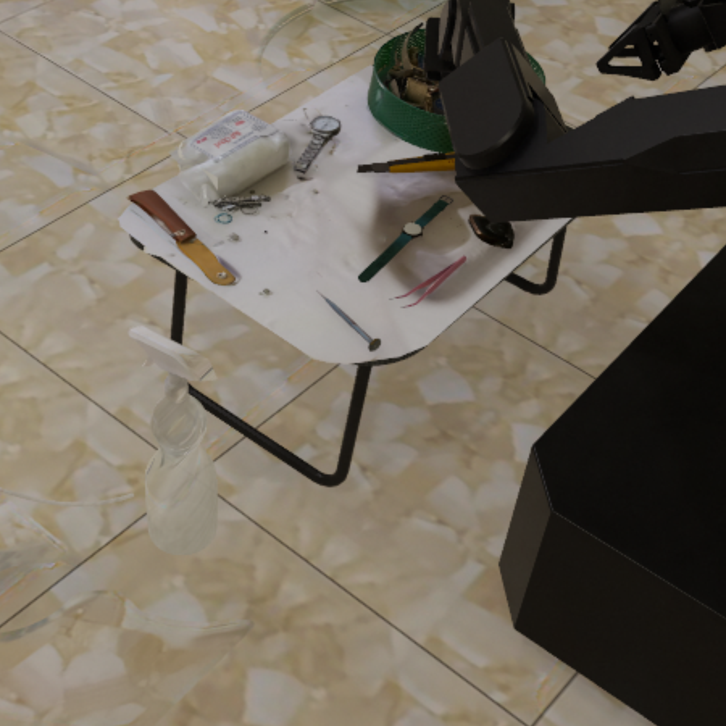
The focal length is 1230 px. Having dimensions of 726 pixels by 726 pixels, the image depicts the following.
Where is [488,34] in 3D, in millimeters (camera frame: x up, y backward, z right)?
(340, -1285, 129)

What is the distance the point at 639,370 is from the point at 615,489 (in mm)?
181

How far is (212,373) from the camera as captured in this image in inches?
48.75

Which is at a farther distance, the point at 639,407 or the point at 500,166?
the point at 639,407

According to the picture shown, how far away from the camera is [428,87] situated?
64.69 inches

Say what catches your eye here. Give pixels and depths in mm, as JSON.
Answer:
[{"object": "yellow utility knife", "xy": [400, 166], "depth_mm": 1539}, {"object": "cotton pack", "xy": [236, 157], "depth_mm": 1470}, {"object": "silver bracelet watch", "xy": [323, 134], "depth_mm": 1564}, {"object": "clear spray bottle", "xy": [168, 499], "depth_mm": 1349}, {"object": "teal strap wristwatch", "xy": [407, 234], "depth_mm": 1454}]

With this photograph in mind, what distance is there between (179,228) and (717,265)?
645 mm

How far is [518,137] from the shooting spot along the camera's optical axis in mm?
1107

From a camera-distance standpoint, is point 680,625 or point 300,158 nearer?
point 680,625

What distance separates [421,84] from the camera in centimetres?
161.7

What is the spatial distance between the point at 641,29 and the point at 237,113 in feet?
1.621

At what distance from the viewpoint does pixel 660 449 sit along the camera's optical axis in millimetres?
1271

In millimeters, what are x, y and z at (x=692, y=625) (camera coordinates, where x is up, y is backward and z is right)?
(-248, -1158, 311)

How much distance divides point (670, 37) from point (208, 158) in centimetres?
56.1

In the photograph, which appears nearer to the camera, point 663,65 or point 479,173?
point 479,173

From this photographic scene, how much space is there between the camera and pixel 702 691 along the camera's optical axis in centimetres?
120.0

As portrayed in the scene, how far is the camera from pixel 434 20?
4.880 feet

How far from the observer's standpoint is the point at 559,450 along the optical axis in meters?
1.257
